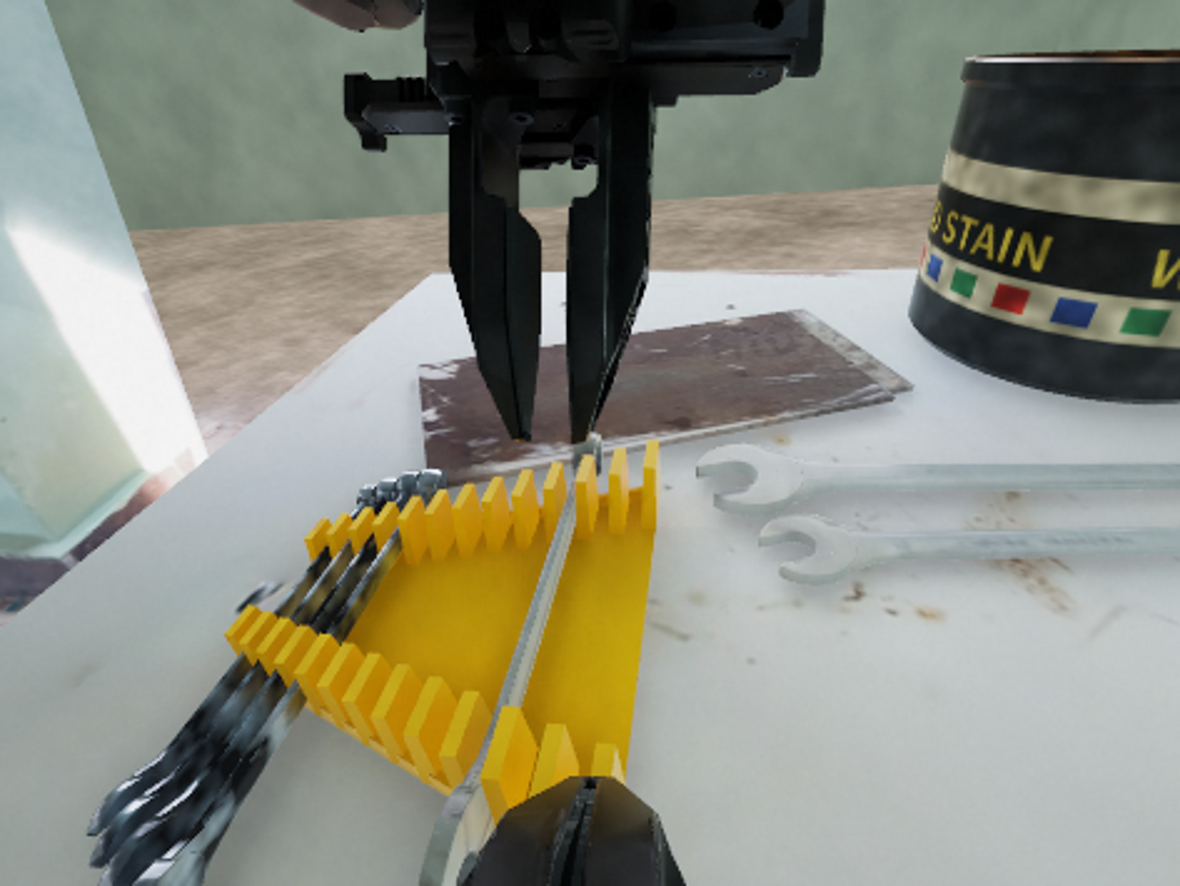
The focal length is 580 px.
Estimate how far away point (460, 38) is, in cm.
10.4
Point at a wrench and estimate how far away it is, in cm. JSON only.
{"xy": [754, 460], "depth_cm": 20.5}
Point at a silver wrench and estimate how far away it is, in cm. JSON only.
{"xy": [178, 872], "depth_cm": 9.9}
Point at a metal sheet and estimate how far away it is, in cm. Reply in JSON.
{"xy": [899, 383], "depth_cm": 25.8}
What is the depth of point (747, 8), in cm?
10.9
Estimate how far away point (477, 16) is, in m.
0.103
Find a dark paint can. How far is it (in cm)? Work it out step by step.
Pixel: (1166, 180)
Edge pixels: (1171, 49), (1171, 403)
Size in the image = 403 - 49 = 354 px
Real size ~ 12.9 cm
Depth = focal length * real size / size in the image = 580 * 12.9 / 354 = 21.1 cm
